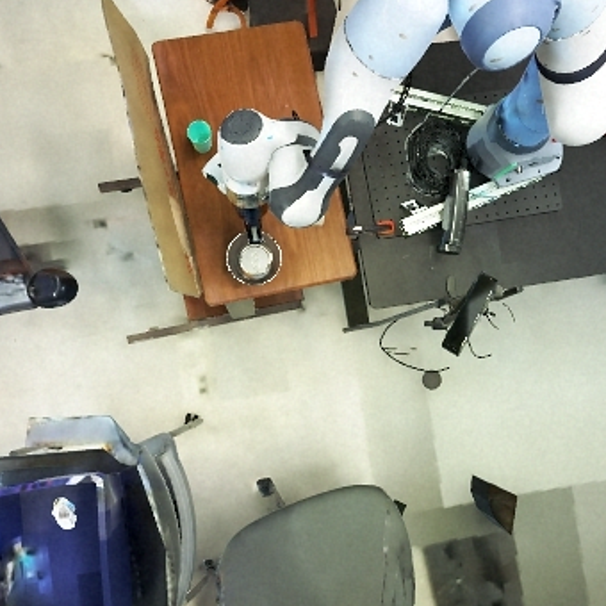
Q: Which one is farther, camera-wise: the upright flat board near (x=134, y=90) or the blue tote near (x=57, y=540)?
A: The blue tote.
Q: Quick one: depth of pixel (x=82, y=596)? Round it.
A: 146cm.
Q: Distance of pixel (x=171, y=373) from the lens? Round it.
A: 204cm.
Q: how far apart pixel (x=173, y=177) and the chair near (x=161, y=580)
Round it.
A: 105cm.
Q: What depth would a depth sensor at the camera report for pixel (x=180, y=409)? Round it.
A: 203cm.
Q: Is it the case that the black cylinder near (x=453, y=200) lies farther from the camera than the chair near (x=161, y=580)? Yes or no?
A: No.
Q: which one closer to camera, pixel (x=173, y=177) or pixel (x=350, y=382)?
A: Pixel (x=173, y=177).
